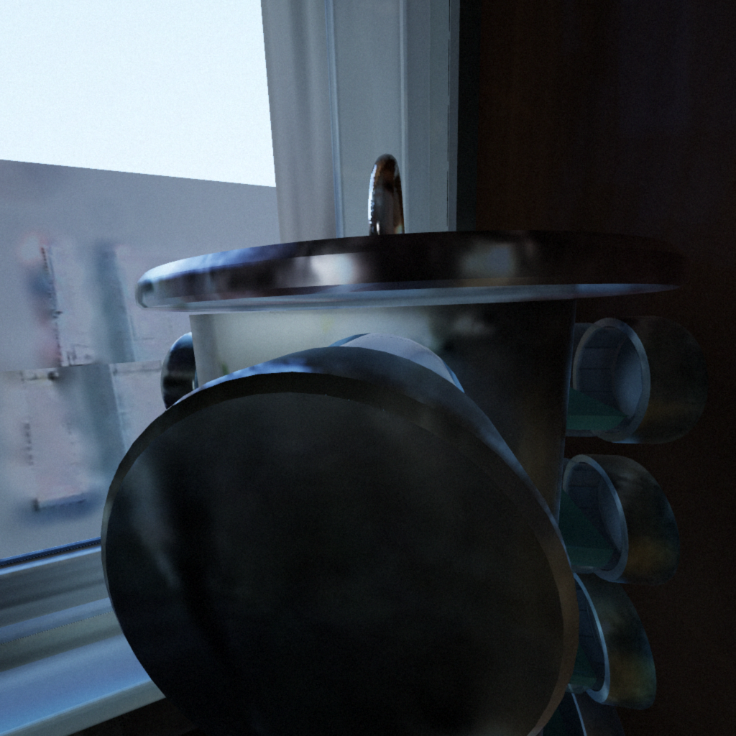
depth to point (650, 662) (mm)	110
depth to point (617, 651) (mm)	112
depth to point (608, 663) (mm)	112
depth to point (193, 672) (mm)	31
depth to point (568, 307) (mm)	66
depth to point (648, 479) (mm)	109
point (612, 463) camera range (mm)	116
